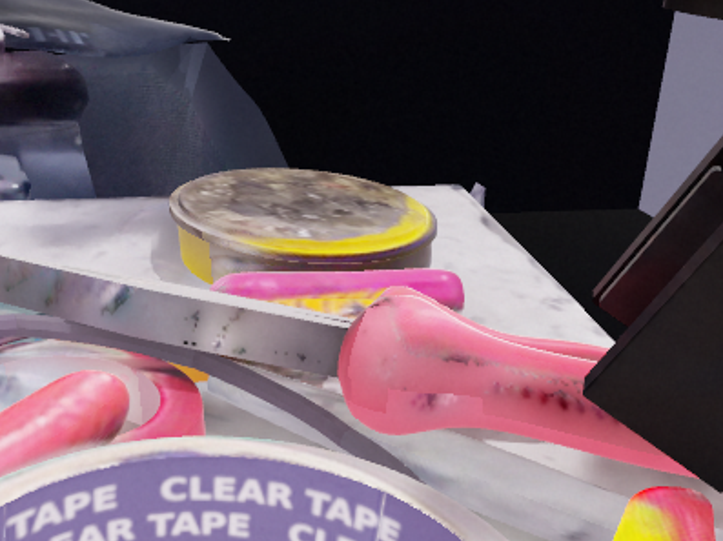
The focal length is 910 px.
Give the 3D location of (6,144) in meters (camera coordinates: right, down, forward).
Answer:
(-0.438, -0.155, 1.110)

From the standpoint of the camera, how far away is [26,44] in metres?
1.220

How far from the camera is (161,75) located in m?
1.377

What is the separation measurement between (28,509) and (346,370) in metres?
0.066

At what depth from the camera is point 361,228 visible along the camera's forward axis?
11.58 inches

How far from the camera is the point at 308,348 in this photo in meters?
0.197

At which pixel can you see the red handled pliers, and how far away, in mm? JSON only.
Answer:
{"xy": [399, 390], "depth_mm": 181}

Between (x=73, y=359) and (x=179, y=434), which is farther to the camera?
(x=73, y=359)

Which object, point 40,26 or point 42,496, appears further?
point 40,26

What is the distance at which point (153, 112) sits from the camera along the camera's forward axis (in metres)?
1.369

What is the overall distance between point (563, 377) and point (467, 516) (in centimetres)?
4.1

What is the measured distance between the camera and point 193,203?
307mm

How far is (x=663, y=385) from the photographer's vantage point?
150 mm

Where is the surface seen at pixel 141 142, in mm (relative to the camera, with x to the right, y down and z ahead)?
(-330, -191, 1355)

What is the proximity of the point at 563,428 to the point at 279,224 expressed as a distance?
13.8 centimetres

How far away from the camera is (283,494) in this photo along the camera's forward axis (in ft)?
0.537

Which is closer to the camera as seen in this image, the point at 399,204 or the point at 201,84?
the point at 399,204
